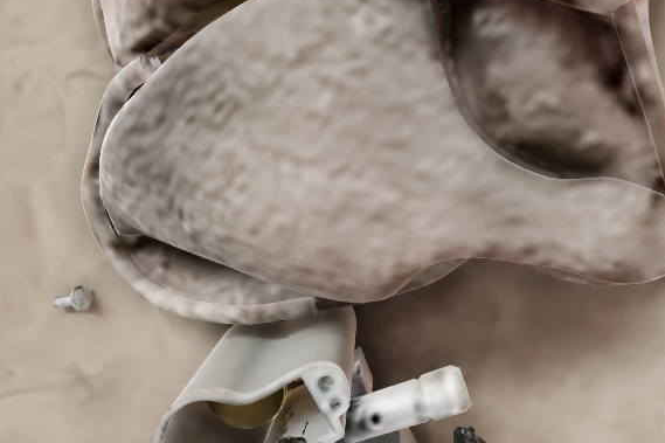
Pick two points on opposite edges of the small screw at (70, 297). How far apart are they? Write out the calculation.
Actual span ≈ 1.2 cm
Endpoints: (53, 297), (92, 297)
Span in the image = 92 − 53 = 39 px
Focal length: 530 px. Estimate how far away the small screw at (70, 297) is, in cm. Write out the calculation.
Depth = focal length × actual span / span in the image = 530 × 1.2 / 39 = 16.3 cm
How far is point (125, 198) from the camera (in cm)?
12.6
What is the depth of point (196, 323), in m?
0.17
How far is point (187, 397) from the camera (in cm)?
11.9
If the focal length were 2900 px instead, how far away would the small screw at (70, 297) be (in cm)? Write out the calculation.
Depth = focal length × actual span / span in the image = 2900 × 1.2 / 39 = 89.2 cm
